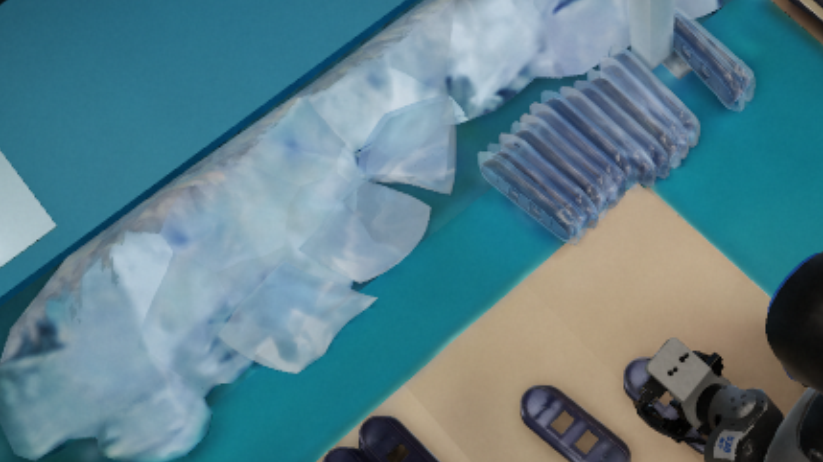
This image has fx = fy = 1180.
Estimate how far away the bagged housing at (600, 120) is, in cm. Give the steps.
True span ~ 16.9 cm
Opposite edges: (570, 86), (653, 180)
Span in pixels = sqrt((653 - 570)**2 + (180 - 86)**2) = 125 px
Depth = focal length * true span / span in pixels = 1180 * 16.9 / 125 = 159.5 cm
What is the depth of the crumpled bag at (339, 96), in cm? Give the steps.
True span ~ 11.9 cm
Opposite edges: (316, 123), (375, 57)
Span in pixels = sqrt((375 - 316)**2 + (123 - 57)**2) = 89 px
Depth = focal length * true span / span in pixels = 1180 * 11.9 / 89 = 157.8 cm
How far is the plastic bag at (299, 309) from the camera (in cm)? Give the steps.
True span ~ 14.0 cm
Opposite edges: (251, 360), (328, 280)
Span in pixels = sqrt((328 - 251)**2 + (360 - 280)**2) = 111 px
Depth = focal length * true span / span in pixels = 1180 * 14.0 / 111 = 148.8 cm
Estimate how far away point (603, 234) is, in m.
1.518
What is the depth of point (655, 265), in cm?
149.5
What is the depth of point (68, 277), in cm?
151.9
